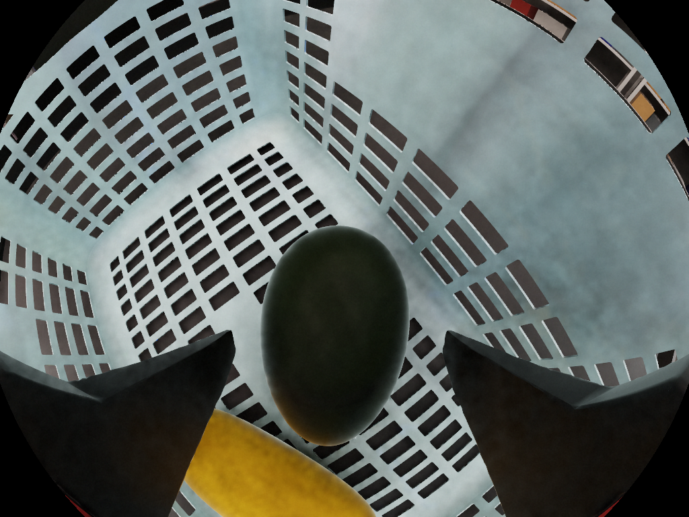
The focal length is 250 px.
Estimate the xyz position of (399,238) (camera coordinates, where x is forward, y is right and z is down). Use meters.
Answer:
(0.151, 0.033, -0.012)

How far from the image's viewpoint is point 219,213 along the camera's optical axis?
0.168 meters

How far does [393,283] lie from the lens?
90 mm

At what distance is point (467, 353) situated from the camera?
0.065 m

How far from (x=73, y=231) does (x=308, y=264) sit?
21.2 cm

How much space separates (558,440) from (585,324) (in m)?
0.063

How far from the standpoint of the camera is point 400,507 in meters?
0.105

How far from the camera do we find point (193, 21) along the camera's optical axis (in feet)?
0.274

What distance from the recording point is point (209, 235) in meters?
0.158

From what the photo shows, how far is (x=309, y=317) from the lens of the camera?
3.10 inches

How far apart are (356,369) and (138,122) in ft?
1.189

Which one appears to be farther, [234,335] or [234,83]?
[234,83]

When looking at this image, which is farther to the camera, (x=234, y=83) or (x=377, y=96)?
(x=234, y=83)

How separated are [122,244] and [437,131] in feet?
0.778

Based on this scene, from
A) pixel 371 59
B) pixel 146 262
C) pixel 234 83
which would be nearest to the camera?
pixel 371 59

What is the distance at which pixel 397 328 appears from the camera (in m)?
0.087

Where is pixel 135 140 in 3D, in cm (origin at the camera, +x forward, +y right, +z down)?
(11.9, -14.5, -8.2)

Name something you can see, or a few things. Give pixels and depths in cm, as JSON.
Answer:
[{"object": "light blue basket", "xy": [509, 87], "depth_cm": 5.0}, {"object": "green mango", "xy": [345, 325], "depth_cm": 7.8}]
